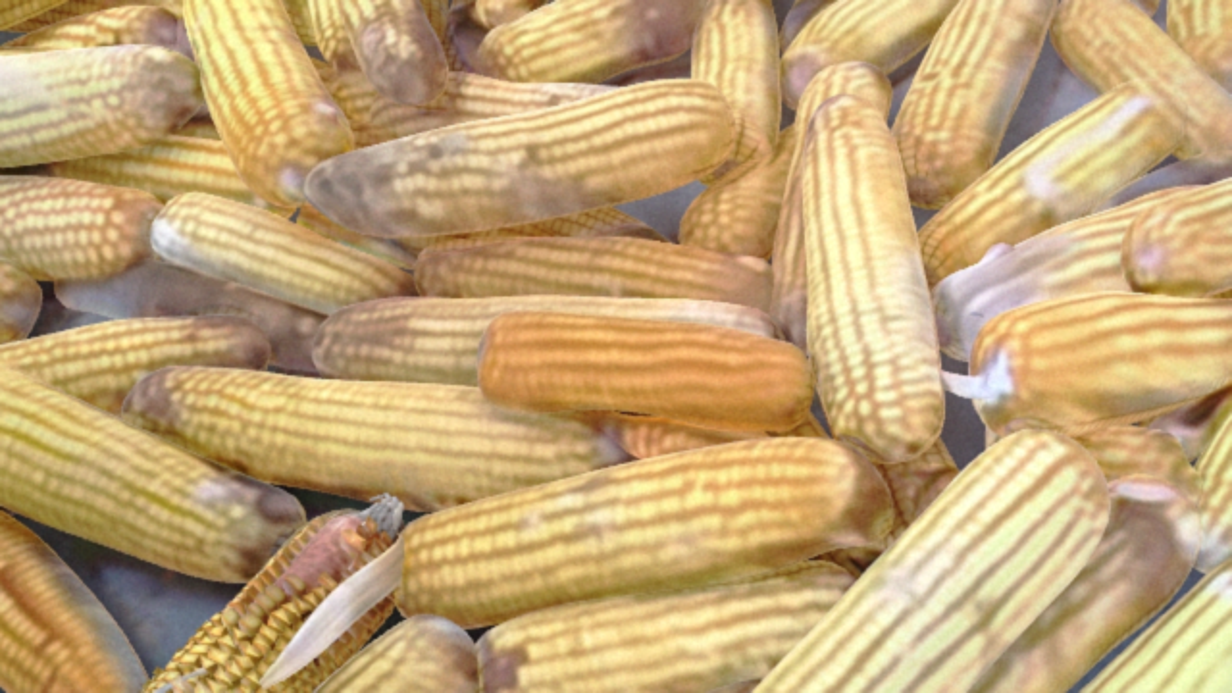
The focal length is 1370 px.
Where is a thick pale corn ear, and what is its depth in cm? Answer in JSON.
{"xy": [112, 114], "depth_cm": 63.2}
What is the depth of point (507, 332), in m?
0.55
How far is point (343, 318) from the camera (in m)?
0.60
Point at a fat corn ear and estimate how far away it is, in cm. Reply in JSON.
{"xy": [199, 518], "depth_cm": 53.8}
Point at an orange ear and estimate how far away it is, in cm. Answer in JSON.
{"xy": [772, 372], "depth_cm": 53.9}
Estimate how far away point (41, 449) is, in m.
0.53
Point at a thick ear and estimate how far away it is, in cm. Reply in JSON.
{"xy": [1030, 526], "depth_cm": 48.3}
